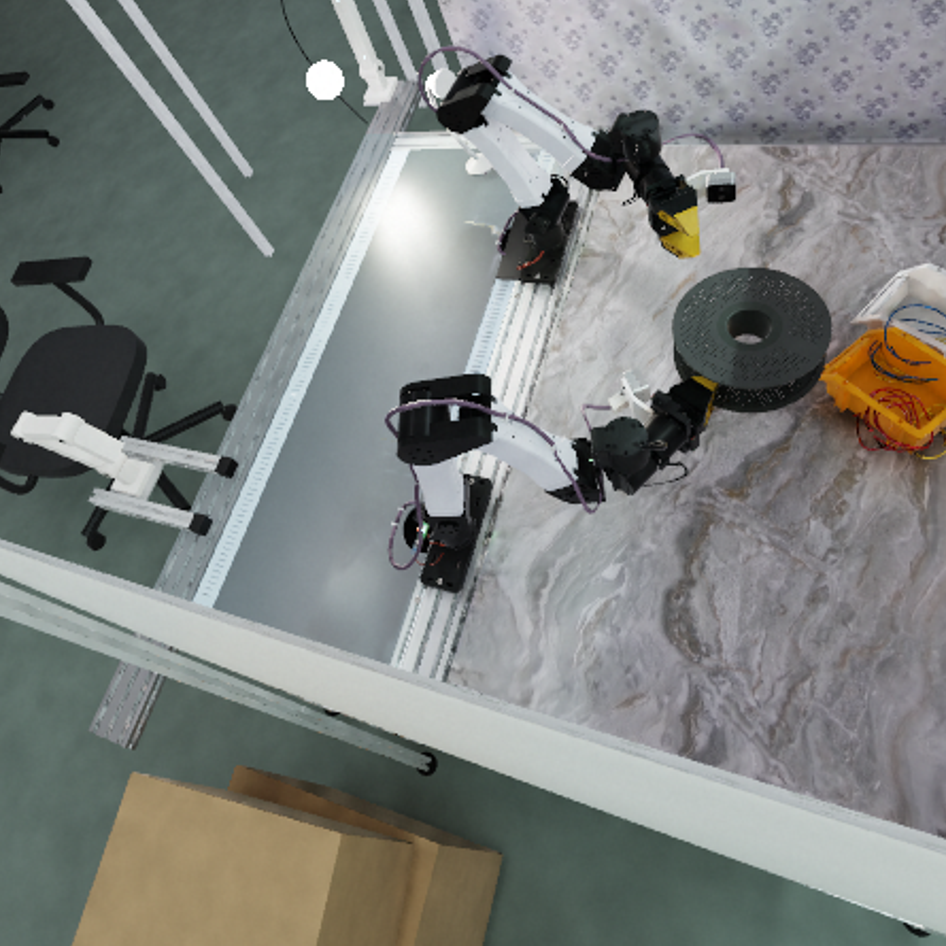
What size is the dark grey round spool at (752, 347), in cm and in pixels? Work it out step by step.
Actual size ≈ 20.5 cm
Edges: (752, 268), (752, 412)
Apparent size = 412 − 268 = 144 px
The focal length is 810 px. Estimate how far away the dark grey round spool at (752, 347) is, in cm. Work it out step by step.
Distance = focal length × actual size / apparent size = 810 × 20.5 / 144 = 115.3 cm
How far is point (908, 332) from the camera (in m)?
1.169
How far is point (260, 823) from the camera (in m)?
1.226
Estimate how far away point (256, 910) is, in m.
1.164
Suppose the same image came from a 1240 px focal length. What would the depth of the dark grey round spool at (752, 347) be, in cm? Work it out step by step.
Distance = focal length × actual size / apparent size = 1240 × 20.5 / 144 = 176.5 cm
